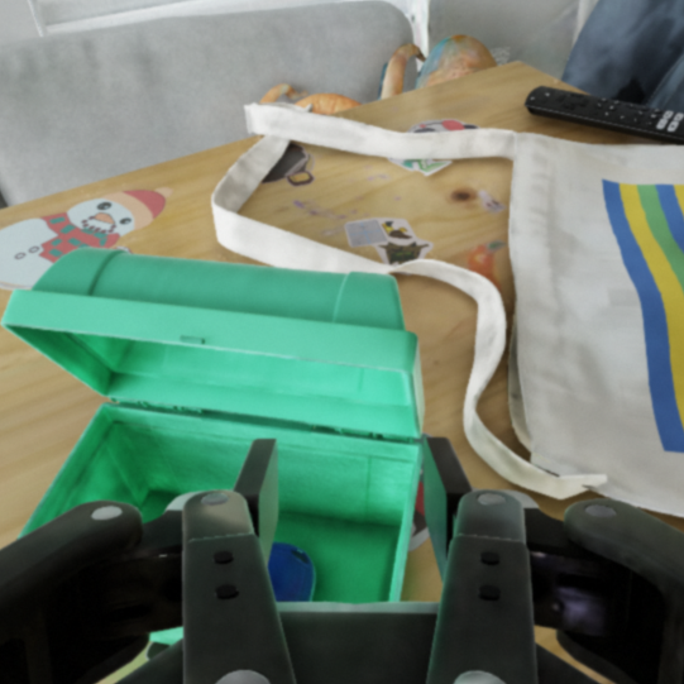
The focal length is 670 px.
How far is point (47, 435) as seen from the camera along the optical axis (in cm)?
35.9

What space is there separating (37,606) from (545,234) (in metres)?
0.41

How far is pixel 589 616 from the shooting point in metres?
0.12

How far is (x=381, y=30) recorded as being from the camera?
4.635 ft

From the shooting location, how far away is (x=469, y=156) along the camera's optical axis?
550mm

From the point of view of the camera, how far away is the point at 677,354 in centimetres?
36.3

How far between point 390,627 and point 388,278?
140 mm

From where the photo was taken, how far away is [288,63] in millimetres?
1366

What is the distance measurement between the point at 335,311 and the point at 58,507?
142 millimetres

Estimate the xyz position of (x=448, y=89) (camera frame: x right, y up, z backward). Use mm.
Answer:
(103, 245, -657)

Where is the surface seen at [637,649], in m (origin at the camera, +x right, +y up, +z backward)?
(0.052, -0.054, -0.116)

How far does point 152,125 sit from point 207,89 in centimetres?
13.0

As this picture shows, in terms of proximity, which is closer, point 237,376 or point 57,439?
point 237,376

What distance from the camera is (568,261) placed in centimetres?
43.2

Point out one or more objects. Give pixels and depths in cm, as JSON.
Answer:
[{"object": "printed tote bag", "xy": [664, 281], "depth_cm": 40.4}, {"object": "black remote", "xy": [578, 110], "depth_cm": 57.8}]

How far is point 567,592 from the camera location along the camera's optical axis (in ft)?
0.38

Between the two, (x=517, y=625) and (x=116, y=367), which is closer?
(x=517, y=625)

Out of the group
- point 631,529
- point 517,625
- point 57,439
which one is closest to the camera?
point 517,625
